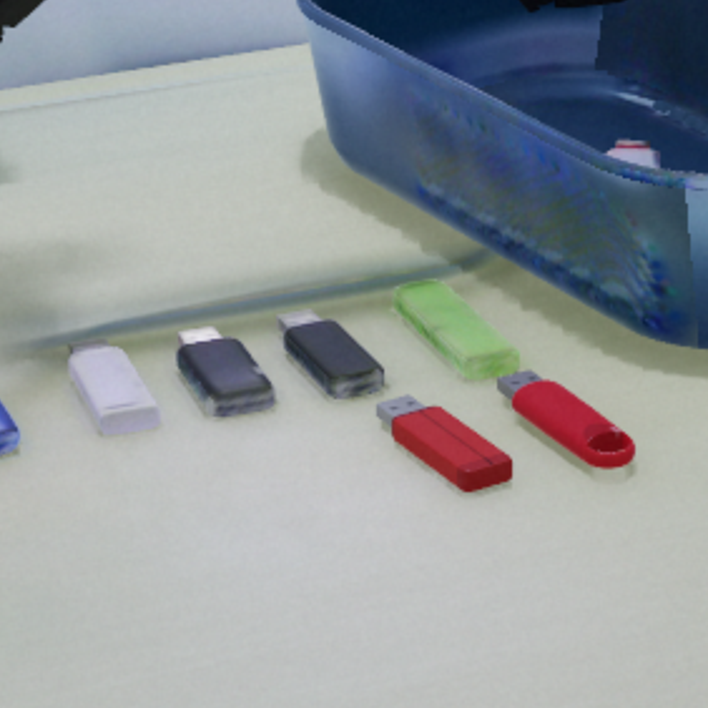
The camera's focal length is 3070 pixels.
depth to the red usb flash drive at x=611, y=443: 89.5 centimeters
farther from camera (pixel x=679, y=51 vs the white usb flash drive at x=89, y=372): pixel x=679, y=51
3D dist the black usb flash drive at x=347, y=377 to the white usb flash drive at x=89, y=372: 8.0 centimeters
the black usb flash drive at x=347, y=377 camera distance: 93.3 centimeters
Euclidean distance the red usb flash drive at x=611, y=443 to pixel x=679, y=51: 29.1 centimeters
depth to pixel x=458, y=124: 100.7 centimeters
pixel x=219, y=395 depth estimate: 92.3 centimeters
depth to pixel x=626, y=144: 109.9 centimeters
